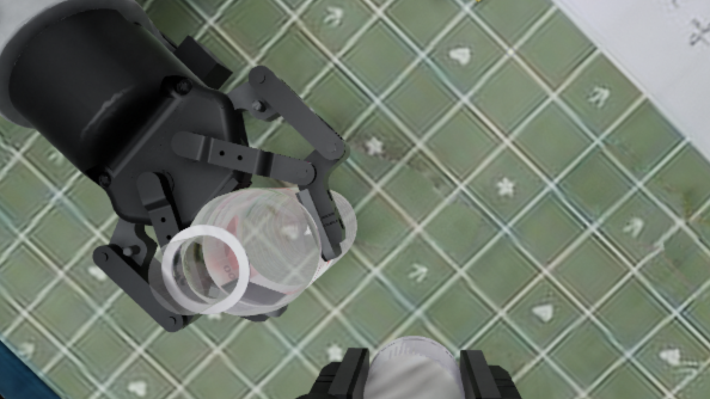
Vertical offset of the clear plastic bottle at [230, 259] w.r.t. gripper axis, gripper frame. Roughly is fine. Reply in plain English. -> Jog 4 cm up.
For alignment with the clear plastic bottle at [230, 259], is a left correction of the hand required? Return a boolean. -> true
